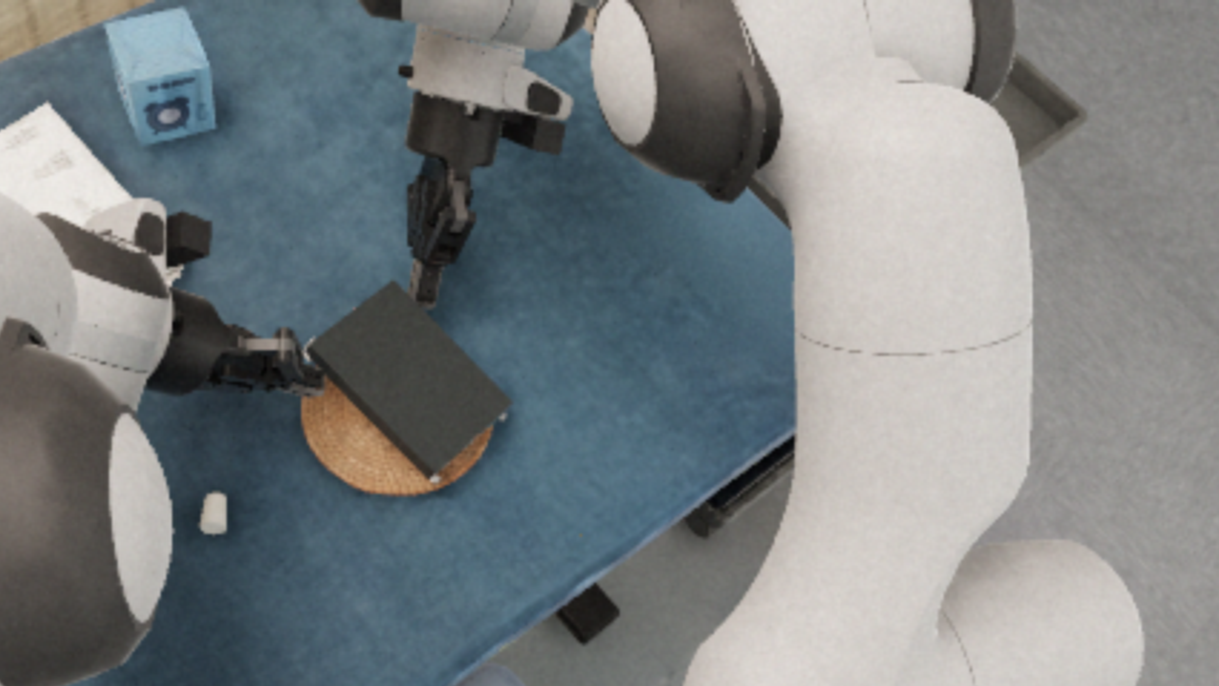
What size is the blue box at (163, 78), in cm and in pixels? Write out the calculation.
Physical size: about 10.7 cm
Endpoints: (149, 14), (177, 137)
Apparent size = sqrt((177 - 149)^2 + (137 - 14)^2) = 126 px
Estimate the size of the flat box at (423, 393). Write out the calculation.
Physical size: about 14.4 cm
Endpoints: (345, 315), (471, 441)
Apparent size = sqrt((471 - 345)^2 + (441 - 315)^2) = 178 px
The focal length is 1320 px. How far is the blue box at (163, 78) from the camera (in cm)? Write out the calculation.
Distance from the camera = focal length * physical size / apparent size = 1320 * 10.7 / 126 = 112.1 cm
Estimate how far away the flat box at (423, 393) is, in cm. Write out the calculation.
Distance from the camera = focal length * physical size / apparent size = 1320 * 14.4 / 178 = 106.8 cm
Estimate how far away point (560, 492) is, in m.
1.10
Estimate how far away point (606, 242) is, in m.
1.24
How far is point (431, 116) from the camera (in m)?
1.05
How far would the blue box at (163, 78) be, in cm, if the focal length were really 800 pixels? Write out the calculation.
Distance from the camera = focal length * physical size / apparent size = 800 * 10.7 / 126 = 67.9 cm
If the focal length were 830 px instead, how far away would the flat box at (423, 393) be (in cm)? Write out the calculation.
Distance from the camera = focal length * physical size / apparent size = 830 * 14.4 / 178 = 67.1 cm
